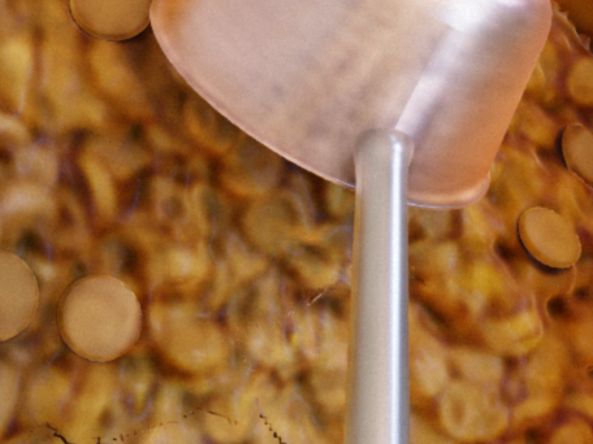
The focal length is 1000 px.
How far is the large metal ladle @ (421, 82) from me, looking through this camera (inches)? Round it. 11 inches or so.
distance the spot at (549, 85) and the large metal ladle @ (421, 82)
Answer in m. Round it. The distance is about 0.18 meters.
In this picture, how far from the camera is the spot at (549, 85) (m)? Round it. The spot at (549, 85) sits about 0.44 meters away.
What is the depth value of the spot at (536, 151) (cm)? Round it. About 43 centimeters from the camera.
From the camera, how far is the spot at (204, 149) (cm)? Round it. About 34 centimeters from the camera.
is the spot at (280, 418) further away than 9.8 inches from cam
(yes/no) yes
